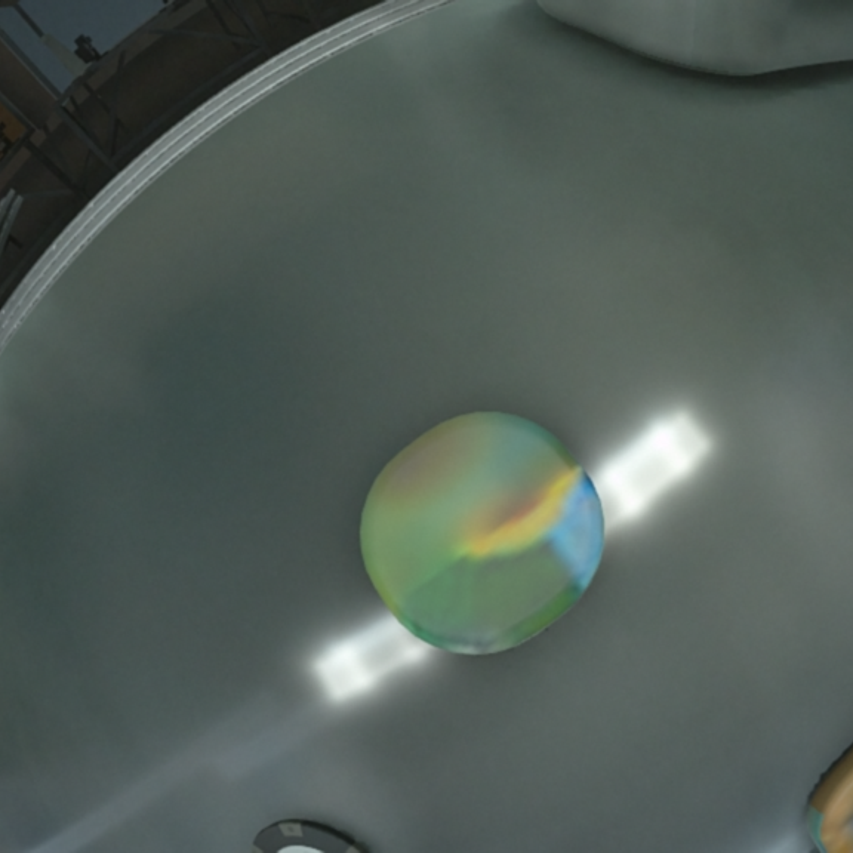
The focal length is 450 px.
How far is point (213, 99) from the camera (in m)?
0.248
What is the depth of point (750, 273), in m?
0.095
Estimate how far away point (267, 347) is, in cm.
12.9
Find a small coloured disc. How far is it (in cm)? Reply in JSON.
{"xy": [523, 511], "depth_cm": 8.1}
